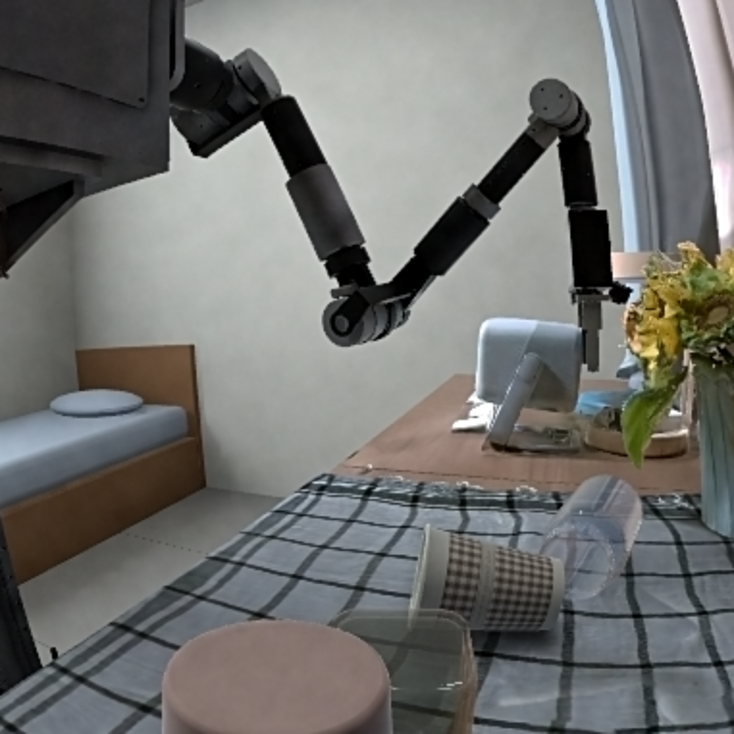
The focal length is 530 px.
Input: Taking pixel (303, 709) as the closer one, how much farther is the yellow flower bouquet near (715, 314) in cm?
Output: Depth difference is 27.9 centimetres.
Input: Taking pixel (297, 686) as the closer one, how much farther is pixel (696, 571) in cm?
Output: Depth difference is 26.3 centimetres.
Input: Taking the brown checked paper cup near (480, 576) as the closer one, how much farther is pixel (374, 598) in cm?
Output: Depth difference is 7.1 centimetres.
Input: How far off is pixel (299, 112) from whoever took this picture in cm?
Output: The camera is 66.1 centimetres from pixel (299, 112).
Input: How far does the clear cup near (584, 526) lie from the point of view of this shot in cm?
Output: Roughly 33.7 centimetres from the viewpoint.
